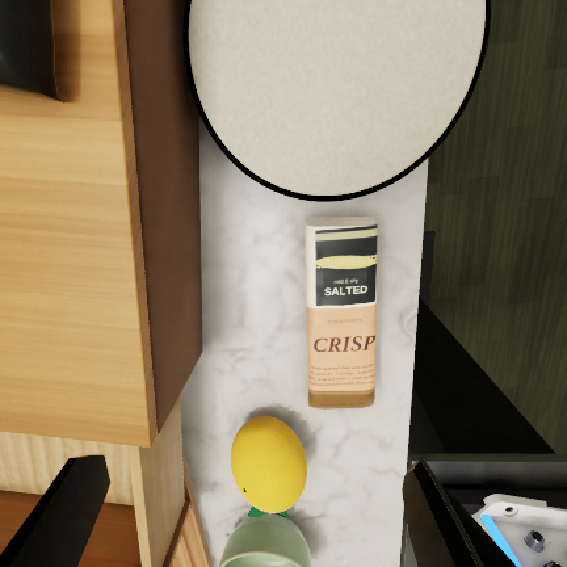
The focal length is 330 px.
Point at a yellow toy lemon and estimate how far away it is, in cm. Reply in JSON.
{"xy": [282, 475], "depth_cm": 32.4}
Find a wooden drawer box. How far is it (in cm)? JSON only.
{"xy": [162, 54], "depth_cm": 19.8}
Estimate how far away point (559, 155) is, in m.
1.06
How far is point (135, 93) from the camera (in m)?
0.17
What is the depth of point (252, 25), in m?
0.21
